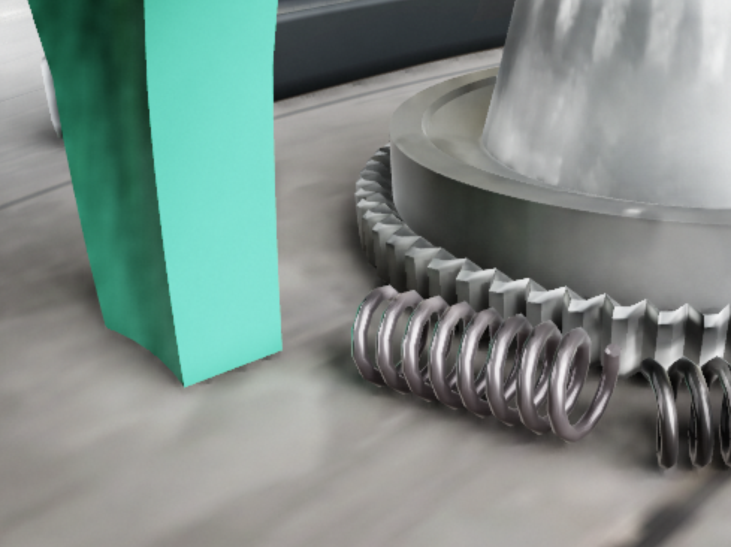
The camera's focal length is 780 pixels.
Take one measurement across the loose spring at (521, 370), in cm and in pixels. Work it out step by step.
Real size ≈ 3.2 cm
Edge pixels: (354, 322), (611, 396)
Size in the image = sqrt((611 - 354)^2 + (396 - 322)^2) = 267 px
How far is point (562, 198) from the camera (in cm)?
9.7
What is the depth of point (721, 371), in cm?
7.8
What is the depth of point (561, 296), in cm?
9.6
